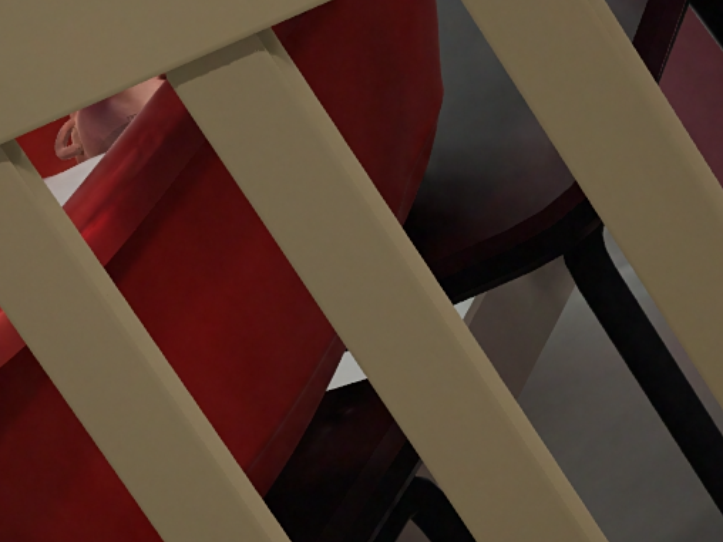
The photo places the spot at (227, 336) at a depth of 2.0 metres.
The photo places the spot at (505, 184) at a depth of 2.3 metres.
In this image, the depth of the spot at (32, 514) is roughly 2.0 metres.
Between the spot at (420, 524) and the spot at (123, 239), the distance is 0.3 metres.
Between the spot at (671, 100) and the spot at (123, 239), the more distant from the lens is the spot at (671, 100).
From where the picture was taken, the spot at (498, 232) is about 2.2 metres away.
